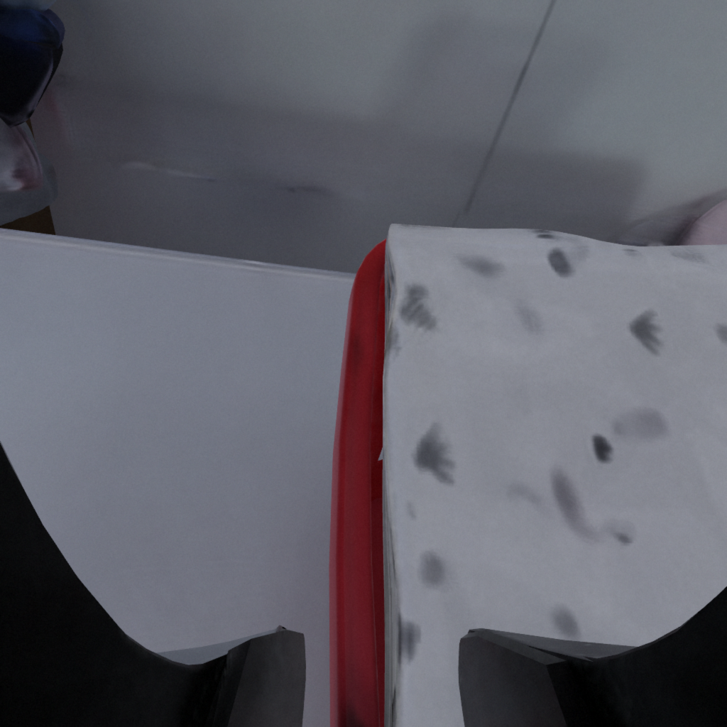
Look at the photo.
Shift needed to aim at pixel 506,259, excluding any forward motion in cm? Round it.
6 to the right, 4 up
Would a 5 cm advance of the TCP along its approach vector fall short of pixel 572,371? (Y/N)
Y
Teleop check — nudging the hand 8.9 cm forward, would it still be short of pixel 353,620? (Y/N)
N
side-to-side offset of pixel 572,371 from fingertips
[cm] Round it.
8 to the right
Report the distance pixel 506,259 lies ahead of the fingertips along the gripper's heading. [cm] Round it. Leave out the unit.
18
